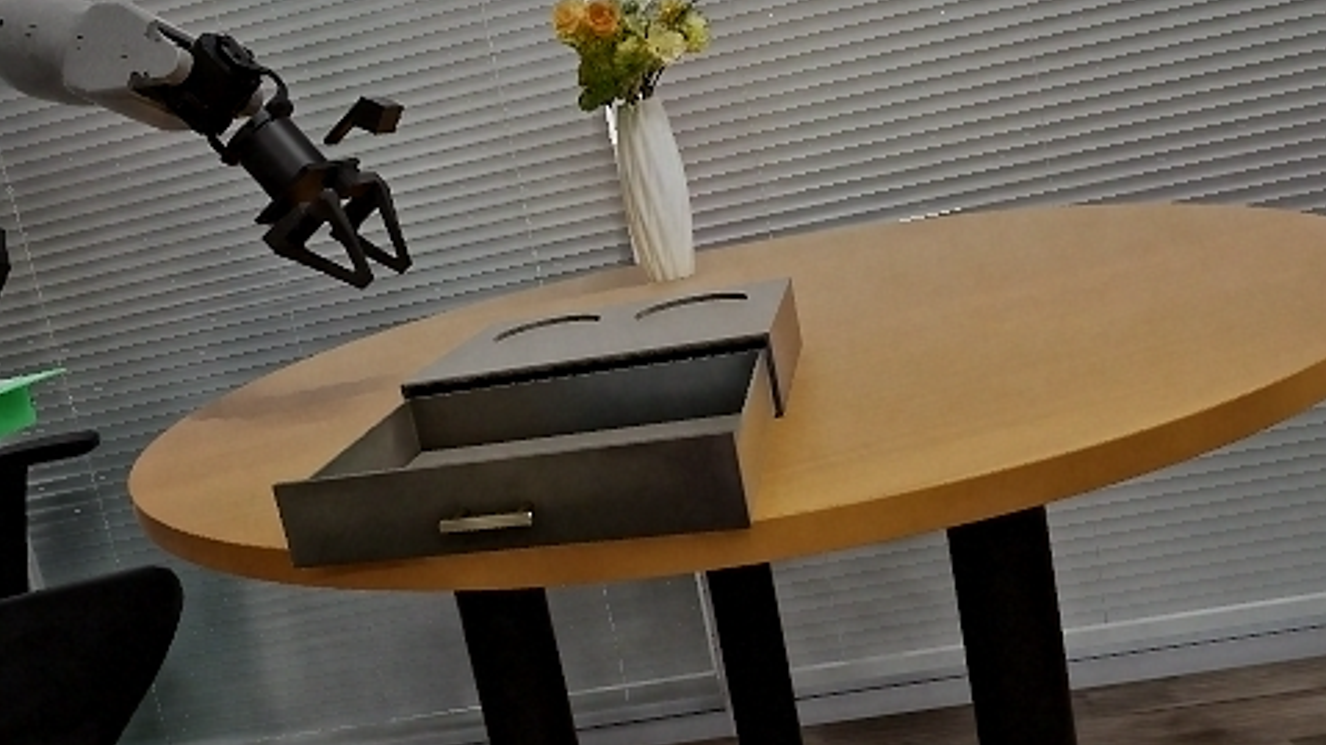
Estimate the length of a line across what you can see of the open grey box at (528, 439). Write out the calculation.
Real span ≈ 29.0 cm
Edge pixels: (313, 473), (788, 399)
Apparent span = √((788 - 313)² + (473 - 399)²) = 481 px
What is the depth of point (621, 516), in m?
0.490
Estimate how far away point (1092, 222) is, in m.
1.053
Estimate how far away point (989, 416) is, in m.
0.555
